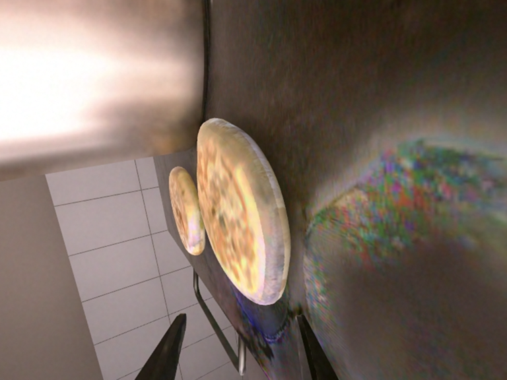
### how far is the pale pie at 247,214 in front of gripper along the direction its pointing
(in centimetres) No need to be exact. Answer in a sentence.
Ignoring sideways offset, the pale pie at 247,214 is ahead of the fingertips along the gripper's pointing direction by 5 centimetres.

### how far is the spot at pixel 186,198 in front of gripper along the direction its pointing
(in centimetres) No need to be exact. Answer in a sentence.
Ignoring sideways offset, the spot at pixel 186,198 is ahead of the fingertips along the gripper's pointing direction by 20 centimetres.

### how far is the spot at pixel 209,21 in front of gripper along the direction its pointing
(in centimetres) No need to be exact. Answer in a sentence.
Ignoring sideways offset, the spot at pixel 209,21 is ahead of the fingertips along the gripper's pointing direction by 15 centimetres.

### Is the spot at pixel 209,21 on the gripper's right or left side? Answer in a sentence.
In this image, the spot at pixel 209,21 sits on the gripper's left.

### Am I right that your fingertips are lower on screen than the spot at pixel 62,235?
Yes.

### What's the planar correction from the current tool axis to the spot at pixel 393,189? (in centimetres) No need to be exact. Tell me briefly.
Shift 5 centimetres right and 5 centimetres up.

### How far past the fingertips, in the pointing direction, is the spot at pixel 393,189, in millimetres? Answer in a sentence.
The spot at pixel 393,189 lies ahead of the gripper tips, along the gripper axis, by 7 millimetres.

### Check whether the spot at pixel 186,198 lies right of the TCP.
no

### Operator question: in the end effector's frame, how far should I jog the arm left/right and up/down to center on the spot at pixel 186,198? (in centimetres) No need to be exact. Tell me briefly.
It's 7 centimetres left and 4 centimetres down.

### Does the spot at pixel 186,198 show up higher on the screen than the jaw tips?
Yes.

